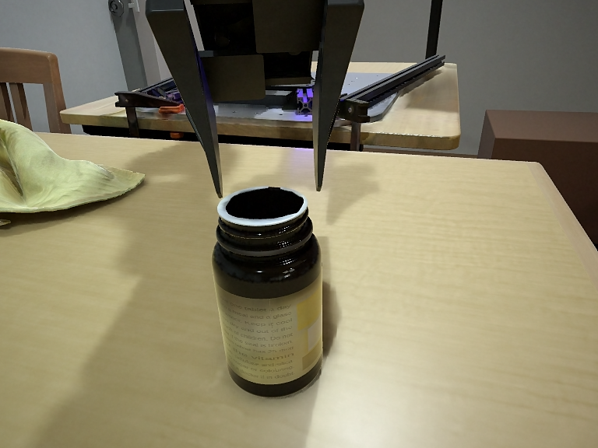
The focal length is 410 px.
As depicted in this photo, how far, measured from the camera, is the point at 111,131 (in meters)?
0.737

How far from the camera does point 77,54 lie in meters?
1.463

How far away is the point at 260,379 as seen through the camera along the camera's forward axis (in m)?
0.177

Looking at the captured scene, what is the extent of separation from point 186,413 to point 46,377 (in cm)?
7.8

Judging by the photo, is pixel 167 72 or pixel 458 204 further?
pixel 167 72

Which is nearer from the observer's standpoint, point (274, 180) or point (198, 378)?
point (198, 378)

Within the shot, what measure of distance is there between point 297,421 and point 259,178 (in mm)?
288

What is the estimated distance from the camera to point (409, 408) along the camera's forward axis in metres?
0.179

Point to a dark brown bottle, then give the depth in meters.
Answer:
(263,287), 0.154 meters

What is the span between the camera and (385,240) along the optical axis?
30.6cm

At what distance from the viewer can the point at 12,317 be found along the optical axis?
24.1 centimetres

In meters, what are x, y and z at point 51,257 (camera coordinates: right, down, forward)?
(-0.182, 0.024, 0.301)

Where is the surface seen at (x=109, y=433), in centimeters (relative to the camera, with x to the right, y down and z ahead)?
(-8.0, 8.9, 17.2)

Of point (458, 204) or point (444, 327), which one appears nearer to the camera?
point (444, 327)

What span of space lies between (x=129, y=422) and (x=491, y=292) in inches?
8.22

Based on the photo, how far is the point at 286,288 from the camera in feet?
0.512

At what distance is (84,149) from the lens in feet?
1.767

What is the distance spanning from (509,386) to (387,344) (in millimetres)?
58

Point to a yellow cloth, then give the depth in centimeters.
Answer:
[26,154], 38.1 centimeters
